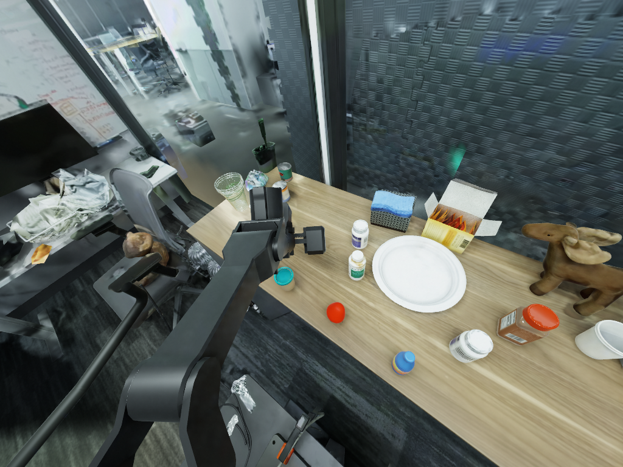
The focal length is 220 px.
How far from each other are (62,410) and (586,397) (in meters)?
0.811

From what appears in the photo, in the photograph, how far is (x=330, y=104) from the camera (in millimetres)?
617

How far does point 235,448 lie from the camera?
0.517 m

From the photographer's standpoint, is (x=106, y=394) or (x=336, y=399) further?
(x=106, y=394)

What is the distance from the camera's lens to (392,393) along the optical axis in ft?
4.102

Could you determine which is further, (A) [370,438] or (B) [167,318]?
(B) [167,318]

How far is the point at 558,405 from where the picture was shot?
1.244ft

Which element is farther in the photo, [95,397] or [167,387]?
[95,397]

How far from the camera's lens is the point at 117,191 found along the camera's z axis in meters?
1.319

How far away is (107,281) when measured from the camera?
1376 millimetres

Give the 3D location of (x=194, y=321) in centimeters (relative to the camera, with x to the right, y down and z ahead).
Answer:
(-9.8, 7.4, 18.1)

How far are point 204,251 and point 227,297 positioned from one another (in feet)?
4.221

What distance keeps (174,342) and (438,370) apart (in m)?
0.487

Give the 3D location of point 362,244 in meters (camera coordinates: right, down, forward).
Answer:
(0.144, 0.030, 0.614)

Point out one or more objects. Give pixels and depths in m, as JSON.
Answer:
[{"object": "white pill bottle", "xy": [465, 356], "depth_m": 0.406}, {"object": "brown plush moose", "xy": [582, 255], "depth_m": 0.389}, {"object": "white plate", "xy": [416, 271], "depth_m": 0.566}, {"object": "clear plastic cup", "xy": [239, 200], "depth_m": 0.755}, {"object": "red lid spice bottle", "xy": [519, 334], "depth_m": 0.411}]

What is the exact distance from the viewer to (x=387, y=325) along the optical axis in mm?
496

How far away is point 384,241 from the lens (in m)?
0.639

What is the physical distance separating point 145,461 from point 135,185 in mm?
1549
